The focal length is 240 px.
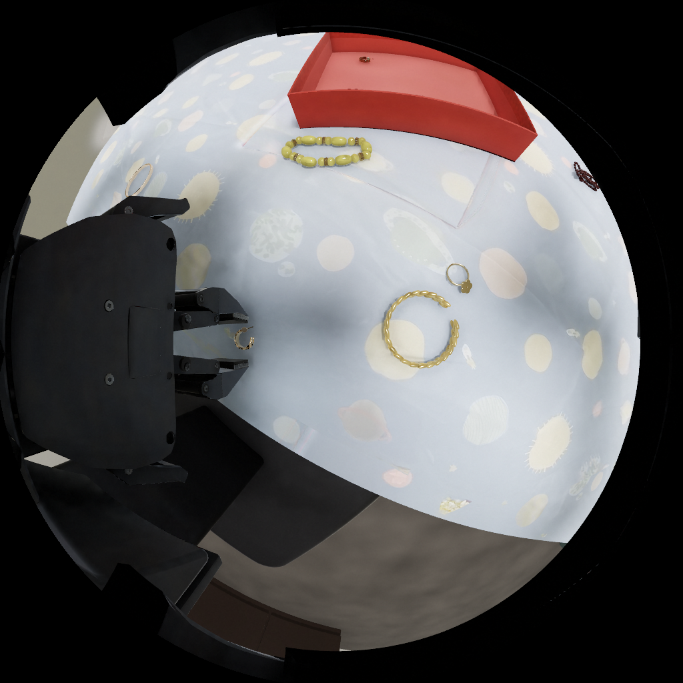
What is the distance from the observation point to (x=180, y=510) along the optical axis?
0.178 metres

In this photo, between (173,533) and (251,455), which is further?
(251,455)

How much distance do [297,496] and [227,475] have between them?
15.4 cm

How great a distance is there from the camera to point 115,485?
0.135 m

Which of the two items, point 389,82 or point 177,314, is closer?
point 177,314

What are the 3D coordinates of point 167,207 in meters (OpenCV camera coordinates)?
(-0.073, -0.056, 0.070)

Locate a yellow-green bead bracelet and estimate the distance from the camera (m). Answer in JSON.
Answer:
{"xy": [307, 161], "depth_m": 0.169}

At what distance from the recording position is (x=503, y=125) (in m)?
0.118

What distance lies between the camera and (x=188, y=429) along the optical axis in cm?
30.2

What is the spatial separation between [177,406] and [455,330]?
0.494 m

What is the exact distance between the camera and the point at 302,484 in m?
0.372

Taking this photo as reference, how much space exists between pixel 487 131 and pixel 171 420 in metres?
0.309

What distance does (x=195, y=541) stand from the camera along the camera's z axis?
15.9 centimetres

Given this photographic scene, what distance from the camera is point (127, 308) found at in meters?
0.044

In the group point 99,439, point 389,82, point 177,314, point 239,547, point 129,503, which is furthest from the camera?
point 239,547

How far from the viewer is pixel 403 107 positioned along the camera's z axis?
0.136 meters

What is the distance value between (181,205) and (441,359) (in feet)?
0.596

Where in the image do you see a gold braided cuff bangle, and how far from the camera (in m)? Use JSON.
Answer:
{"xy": [446, 354], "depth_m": 0.161}

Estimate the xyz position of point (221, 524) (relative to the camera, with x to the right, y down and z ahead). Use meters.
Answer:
(-0.279, 0.426, 0.391)
